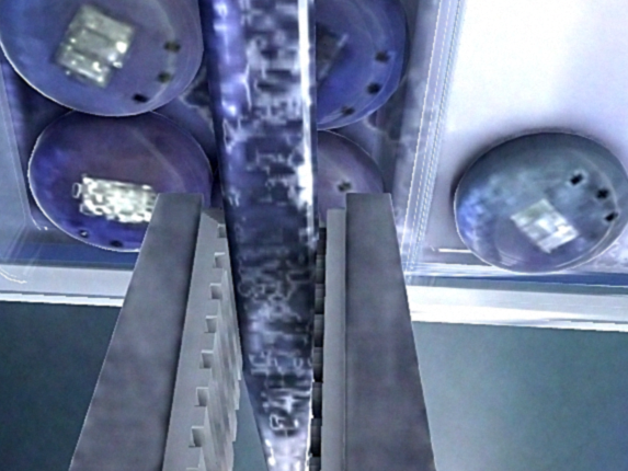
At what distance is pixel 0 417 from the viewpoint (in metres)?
0.247

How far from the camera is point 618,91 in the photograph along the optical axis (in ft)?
0.493

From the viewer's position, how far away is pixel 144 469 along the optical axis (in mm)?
85

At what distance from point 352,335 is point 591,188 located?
0.074 m

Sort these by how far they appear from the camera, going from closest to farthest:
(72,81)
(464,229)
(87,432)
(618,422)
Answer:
(87,432)
(72,81)
(464,229)
(618,422)

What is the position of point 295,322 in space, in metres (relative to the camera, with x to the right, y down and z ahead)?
(-0.002, 0.010, 0.115)

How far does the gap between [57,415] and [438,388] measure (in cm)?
9.1

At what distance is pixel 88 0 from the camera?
0.436 feet

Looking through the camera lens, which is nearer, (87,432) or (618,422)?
(87,432)

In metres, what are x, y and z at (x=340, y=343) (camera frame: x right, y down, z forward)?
(0.002, 0.010, 0.095)

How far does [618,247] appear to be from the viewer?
17.4 centimetres

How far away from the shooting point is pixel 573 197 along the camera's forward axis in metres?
0.156

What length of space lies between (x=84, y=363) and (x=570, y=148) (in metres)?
0.127

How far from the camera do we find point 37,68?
0.464ft

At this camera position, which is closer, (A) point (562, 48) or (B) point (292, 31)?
(B) point (292, 31)

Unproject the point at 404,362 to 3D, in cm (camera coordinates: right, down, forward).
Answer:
(0.8, 1.2, 9.2)

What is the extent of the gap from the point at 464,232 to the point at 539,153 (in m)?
0.020

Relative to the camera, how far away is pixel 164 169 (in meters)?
0.154

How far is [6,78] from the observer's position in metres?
0.152

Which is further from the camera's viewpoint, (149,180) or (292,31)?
(149,180)

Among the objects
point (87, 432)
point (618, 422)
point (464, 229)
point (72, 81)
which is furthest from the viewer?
point (618, 422)

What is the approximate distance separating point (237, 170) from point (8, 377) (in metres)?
0.154
